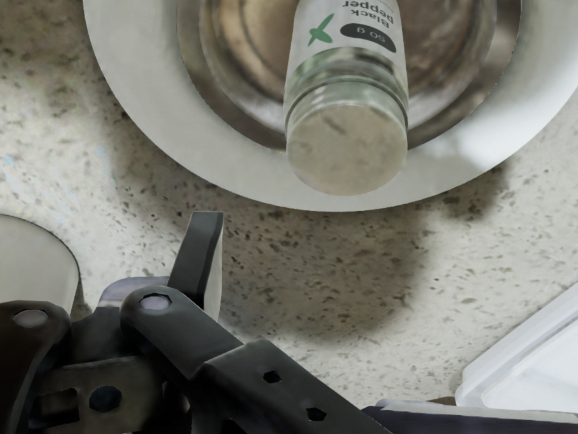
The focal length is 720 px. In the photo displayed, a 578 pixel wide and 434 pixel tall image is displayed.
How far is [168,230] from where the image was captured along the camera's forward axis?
1.407ft

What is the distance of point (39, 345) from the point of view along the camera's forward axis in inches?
4.14

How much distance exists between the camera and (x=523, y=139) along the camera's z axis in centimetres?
35.1

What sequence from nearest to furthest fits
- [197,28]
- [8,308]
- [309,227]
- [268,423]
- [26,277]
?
1. [268,423]
2. [8,308]
3. [197,28]
4. [26,277]
5. [309,227]

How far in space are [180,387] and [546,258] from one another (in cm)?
38.0

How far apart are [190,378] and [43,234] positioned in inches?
13.72

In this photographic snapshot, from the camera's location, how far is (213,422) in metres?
0.098

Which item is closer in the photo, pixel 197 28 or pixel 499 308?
pixel 197 28

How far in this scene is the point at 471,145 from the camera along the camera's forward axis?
358 millimetres

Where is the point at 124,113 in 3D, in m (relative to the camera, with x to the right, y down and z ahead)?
(-0.084, -0.053, 0.368)

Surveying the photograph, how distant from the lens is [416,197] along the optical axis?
14.94 inches

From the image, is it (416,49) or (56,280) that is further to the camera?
(56,280)

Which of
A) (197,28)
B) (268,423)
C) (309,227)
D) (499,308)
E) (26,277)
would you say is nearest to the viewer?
(268,423)

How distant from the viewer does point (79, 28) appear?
334 millimetres

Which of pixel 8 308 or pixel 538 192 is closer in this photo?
pixel 8 308

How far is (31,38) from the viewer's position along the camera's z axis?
338mm

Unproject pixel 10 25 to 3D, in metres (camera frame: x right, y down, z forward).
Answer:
(-0.129, -0.088, 0.334)

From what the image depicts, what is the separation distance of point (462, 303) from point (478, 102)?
186 mm

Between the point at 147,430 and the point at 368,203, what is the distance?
27.3 centimetres

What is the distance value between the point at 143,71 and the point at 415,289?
230mm

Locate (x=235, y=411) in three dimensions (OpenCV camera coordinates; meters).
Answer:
(-0.007, 0.025, 0.093)

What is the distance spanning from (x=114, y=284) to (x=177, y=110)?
22.4 cm

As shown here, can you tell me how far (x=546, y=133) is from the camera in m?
0.375
